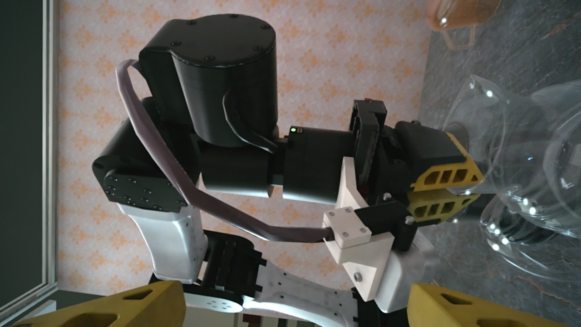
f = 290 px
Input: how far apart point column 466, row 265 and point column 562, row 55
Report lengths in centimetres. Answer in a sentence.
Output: Going straight from point column 466, row 265 to point column 562, row 55 covers 30.0 centimetres.
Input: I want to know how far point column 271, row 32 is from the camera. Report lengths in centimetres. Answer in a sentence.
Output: The distance between the lens and point column 271, row 32 is 15.8 centimetres.
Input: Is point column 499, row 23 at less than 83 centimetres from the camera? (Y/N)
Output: Y.
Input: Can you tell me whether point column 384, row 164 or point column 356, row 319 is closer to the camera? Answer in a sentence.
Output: Weighing point column 384, row 164 against point column 356, row 319 for camera distance, the nearer is point column 384, row 164.
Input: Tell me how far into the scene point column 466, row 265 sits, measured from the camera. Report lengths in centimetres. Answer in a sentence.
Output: Looking through the camera, point column 466, row 265 is about 44.2 centimetres away.
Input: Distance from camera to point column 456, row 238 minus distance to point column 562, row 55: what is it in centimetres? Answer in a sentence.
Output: The extra depth of point column 456, row 238 over point column 562, row 55 is 16.4 centimetres.
